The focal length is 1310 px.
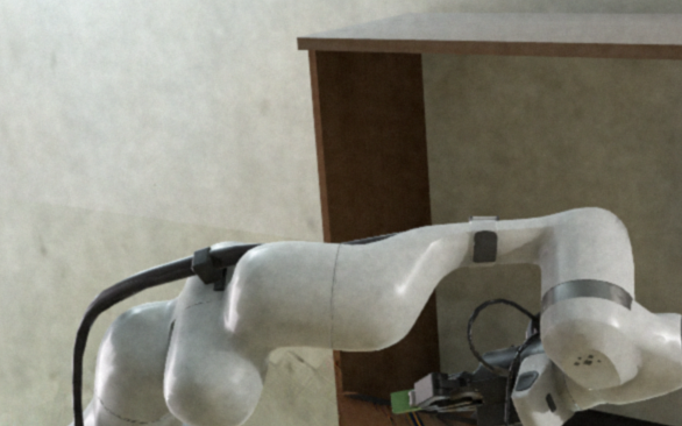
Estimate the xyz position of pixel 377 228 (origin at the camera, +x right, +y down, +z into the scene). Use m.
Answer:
(0.051, 0.022, 1.816)

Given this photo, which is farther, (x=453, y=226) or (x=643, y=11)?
(x=643, y=11)

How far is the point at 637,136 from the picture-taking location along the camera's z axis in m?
1.681

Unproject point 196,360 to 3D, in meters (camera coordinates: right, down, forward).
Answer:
(-0.149, 0.152, 1.350)

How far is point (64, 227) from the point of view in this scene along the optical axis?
2.483 metres

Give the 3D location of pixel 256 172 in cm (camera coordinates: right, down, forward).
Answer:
(-13.7, -6.5, 213.7)

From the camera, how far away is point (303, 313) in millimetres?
1315

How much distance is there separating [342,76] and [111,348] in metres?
0.503

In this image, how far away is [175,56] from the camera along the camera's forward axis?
218.9cm

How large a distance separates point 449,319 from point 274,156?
40.0 cm

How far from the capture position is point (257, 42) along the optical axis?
206.7 centimetres

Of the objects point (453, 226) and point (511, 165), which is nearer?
point (453, 226)

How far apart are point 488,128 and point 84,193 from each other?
91.2 cm

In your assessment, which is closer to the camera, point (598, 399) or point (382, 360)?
point (598, 399)

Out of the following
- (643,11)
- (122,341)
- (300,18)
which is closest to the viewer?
(122,341)

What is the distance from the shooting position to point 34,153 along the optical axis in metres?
2.486

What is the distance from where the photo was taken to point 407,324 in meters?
1.341

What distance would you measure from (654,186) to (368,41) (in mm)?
418

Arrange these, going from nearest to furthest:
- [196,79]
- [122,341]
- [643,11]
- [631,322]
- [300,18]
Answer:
[631,322] → [122,341] → [643,11] → [300,18] → [196,79]

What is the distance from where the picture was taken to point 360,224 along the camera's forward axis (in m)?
1.783

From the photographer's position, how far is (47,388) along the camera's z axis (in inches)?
103.93

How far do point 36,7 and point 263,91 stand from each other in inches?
21.62

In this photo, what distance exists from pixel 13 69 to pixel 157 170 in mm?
397
